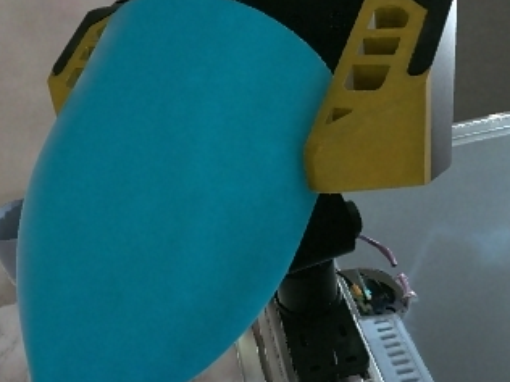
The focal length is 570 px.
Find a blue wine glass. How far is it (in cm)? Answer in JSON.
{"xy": [163, 107], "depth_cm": 13.5}
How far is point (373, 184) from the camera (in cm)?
15.7
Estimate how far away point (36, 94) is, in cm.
76.5
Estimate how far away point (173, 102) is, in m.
0.136
